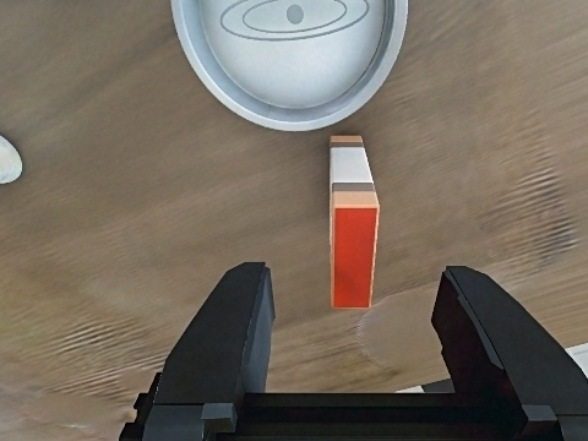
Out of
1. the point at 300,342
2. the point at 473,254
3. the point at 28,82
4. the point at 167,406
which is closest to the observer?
the point at 167,406

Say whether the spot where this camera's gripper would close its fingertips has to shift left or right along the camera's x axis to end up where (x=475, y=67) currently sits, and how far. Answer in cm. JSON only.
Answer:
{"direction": "right", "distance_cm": 6.3}

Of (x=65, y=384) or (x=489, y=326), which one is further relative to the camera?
(x=65, y=384)

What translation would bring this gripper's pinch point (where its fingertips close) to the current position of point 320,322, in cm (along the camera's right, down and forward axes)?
(0.0, 5.0, 13.6)

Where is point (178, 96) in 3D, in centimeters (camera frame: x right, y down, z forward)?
(-5.4, -5.9, 17.2)

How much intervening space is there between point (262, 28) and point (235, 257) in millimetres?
144

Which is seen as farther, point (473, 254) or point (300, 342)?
point (300, 342)

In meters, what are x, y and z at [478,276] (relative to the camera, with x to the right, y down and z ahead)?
(0.053, 0.016, 0.096)

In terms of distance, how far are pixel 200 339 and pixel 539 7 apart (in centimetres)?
17.9

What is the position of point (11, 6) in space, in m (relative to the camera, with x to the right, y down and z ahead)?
(-0.117, -0.089, 0.159)

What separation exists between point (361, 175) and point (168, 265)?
14.8 centimetres

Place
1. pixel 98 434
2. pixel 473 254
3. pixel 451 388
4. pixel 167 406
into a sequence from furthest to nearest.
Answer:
pixel 451 388 > pixel 98 434 > pixel 473 254 > pixel 167 406

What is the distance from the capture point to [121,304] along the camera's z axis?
0.25 m

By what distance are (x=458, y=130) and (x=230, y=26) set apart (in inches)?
4.68

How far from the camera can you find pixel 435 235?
0.20 meters

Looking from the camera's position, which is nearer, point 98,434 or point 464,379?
point 464,379

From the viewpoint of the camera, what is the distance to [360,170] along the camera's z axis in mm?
136

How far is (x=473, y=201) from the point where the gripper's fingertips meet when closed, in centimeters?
11.6

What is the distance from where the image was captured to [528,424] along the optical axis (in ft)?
0.20

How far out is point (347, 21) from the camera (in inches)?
3.98

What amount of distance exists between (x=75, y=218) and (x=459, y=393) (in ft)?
0.71

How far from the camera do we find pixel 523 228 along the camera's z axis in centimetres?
19.4

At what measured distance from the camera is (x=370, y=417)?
74 millimetres

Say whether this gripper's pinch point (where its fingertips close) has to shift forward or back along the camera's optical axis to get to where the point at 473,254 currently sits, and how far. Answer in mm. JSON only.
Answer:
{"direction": "forward", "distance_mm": 96}

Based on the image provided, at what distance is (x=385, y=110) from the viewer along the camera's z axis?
0.17m

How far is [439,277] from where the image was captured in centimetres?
21.8

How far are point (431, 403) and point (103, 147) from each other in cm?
18.8
